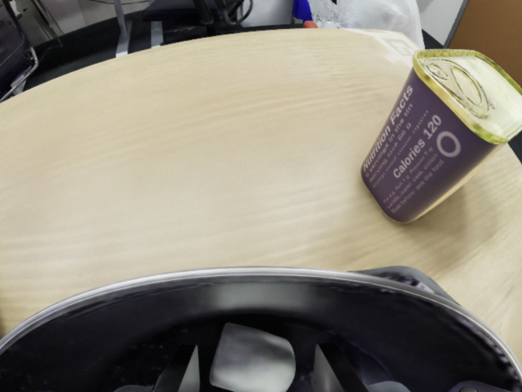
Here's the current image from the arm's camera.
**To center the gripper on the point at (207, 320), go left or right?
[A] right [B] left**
[B]

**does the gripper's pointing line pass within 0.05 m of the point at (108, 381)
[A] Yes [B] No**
[B]

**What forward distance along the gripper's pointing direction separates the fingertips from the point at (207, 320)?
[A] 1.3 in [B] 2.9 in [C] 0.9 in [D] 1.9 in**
[C]

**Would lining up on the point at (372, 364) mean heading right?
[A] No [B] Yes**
[B]

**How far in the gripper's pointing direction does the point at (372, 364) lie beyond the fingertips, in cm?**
1.3 cm

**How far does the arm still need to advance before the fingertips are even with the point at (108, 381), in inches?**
0.3 in

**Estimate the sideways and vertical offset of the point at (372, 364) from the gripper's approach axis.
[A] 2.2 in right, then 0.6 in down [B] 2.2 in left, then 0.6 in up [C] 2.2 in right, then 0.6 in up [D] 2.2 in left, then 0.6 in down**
[A]

